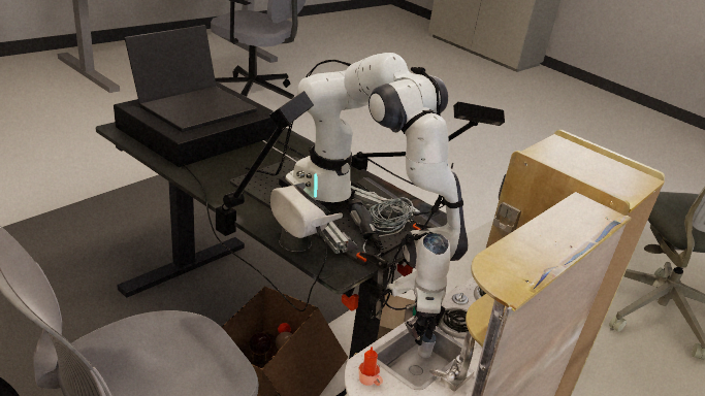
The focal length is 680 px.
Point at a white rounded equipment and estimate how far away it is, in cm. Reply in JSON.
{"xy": [290, 205], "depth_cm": 187.0}
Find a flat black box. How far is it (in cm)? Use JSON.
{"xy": [132, 120], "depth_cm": 232.9}
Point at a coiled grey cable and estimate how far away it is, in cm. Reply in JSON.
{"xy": [407, 210], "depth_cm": 213.0}
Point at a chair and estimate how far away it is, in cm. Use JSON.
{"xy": [188, 395], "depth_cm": 175.6}
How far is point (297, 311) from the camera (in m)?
2.571
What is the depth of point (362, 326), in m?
2.242
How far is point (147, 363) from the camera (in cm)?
182.4
